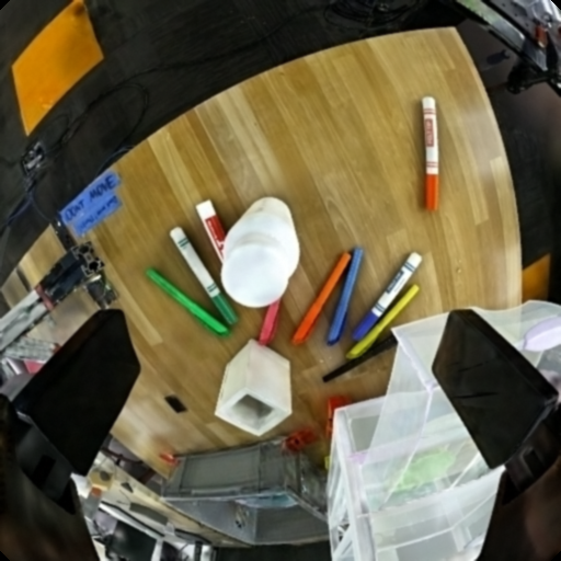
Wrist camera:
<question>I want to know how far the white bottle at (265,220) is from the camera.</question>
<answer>About 6.2 inches.</answer>
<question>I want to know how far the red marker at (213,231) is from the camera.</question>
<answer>About 11.2 inches.</answer>
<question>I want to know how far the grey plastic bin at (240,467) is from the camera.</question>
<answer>About 16.2 inches.</answer>
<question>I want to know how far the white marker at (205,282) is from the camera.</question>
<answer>About 12.2 inches.</answer>
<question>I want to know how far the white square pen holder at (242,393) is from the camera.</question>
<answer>About 10.8 inches.</answer>
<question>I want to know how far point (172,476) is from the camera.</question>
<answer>About 17.1 inches.</answer>
